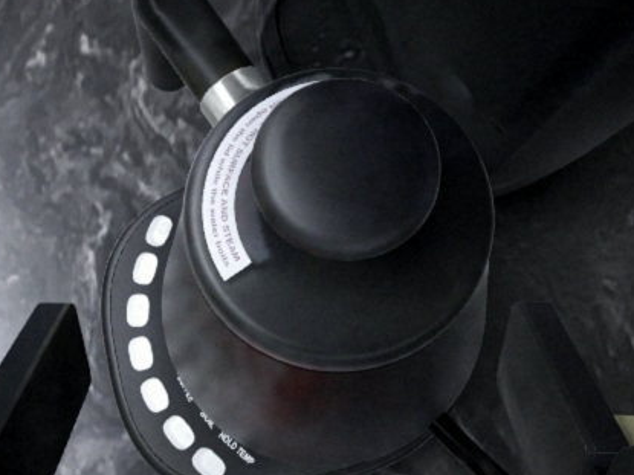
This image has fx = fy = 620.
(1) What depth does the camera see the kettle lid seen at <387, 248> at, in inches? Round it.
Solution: 5 inches or so.
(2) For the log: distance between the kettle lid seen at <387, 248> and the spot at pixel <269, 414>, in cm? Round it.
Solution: About 10 centimeters, straight-line.
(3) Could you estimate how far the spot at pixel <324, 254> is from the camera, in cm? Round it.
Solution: Depth: 11 centimeters.
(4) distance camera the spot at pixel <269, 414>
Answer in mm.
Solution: Its depth is about 195 millimeters.
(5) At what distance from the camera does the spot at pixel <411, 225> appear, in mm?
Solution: It's about 115 millimeters away.
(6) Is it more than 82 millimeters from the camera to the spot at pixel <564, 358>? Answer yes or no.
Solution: yes
